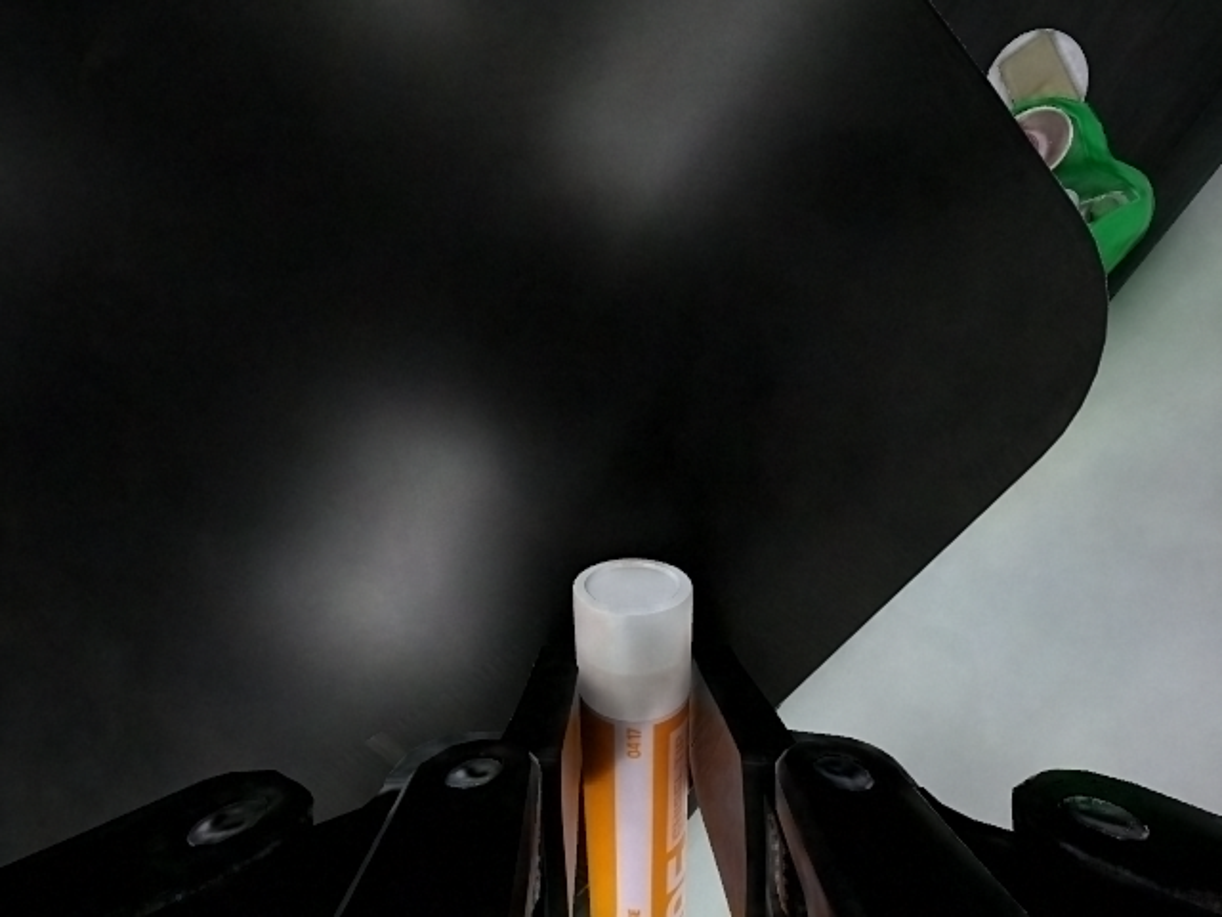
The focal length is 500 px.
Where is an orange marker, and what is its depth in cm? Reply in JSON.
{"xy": [644, 746], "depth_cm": 7.3}
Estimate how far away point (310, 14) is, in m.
0.071
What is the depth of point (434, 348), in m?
0.080
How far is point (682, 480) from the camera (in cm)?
8.5
